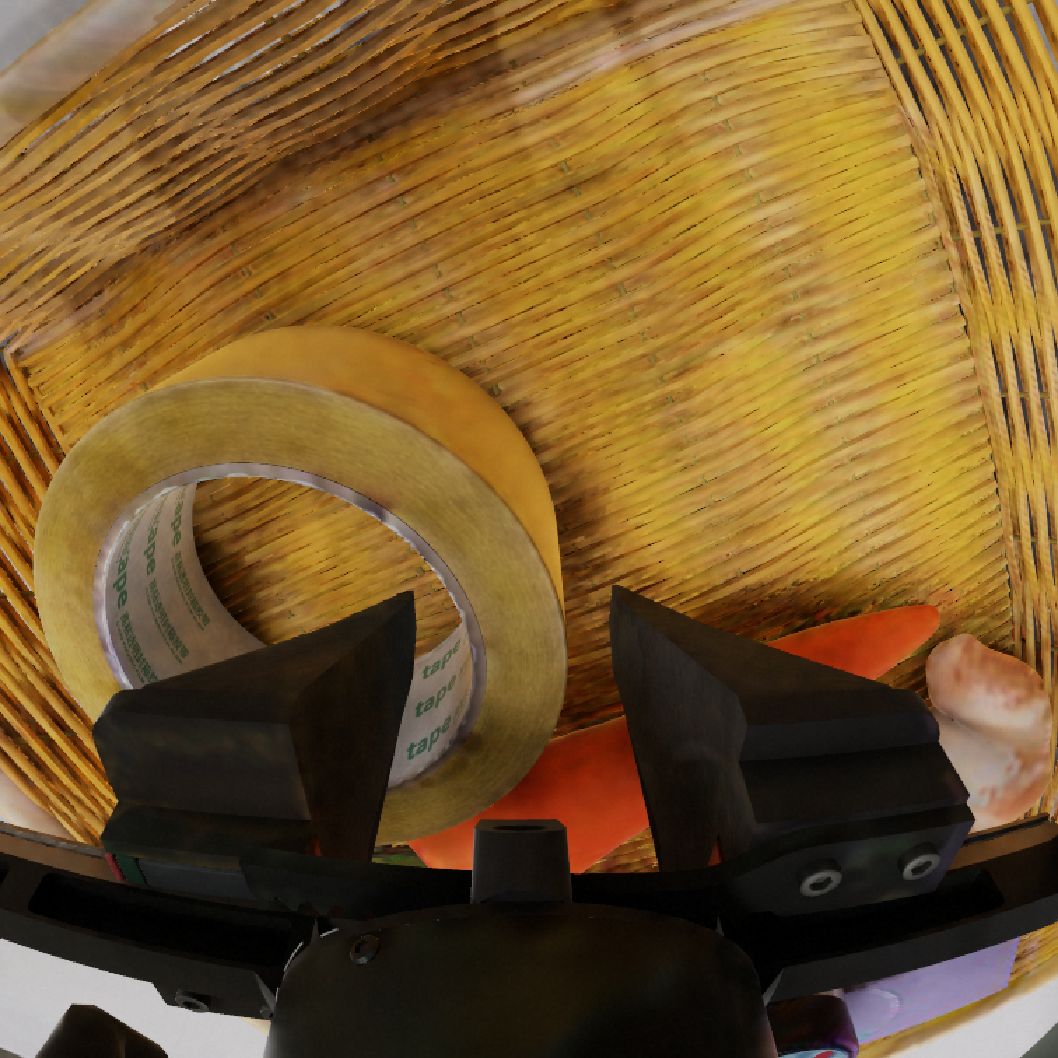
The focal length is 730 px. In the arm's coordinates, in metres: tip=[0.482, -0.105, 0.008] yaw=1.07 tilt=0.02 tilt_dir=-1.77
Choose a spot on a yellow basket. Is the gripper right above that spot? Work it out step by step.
Yellow basket: at (701, 206)
Going straight down, the gripper lands at: (513, 565)
Offset right in the image: about 0.041 m
Offset up in the image: about 0.085 m
Image right, in the arm's axes = (cos(yaw), sin(yaw)) = (cos(1.07), sin(1.07)) = (0.480, 0.877)
Image up, in the arm's axes = (-sin(yaw), cos(yaw)) = (-0.877, 0.480)
Move = offset right * image right + offset up * image up = 0.041 * (0.480, 0.877) + 0.085 * (-0.877, 0.480) = (-0.055, 0.077) m
Target = tip + move = (0.482, -0.105) + (-0.055, 0.077) = (0.427, -0.028) m
Distance to move = sqrt((-0.055)^2 + 0.077^2) = 0.095 m
Lined up (within 0.02 m)? 0.095 >= 0.02, so no
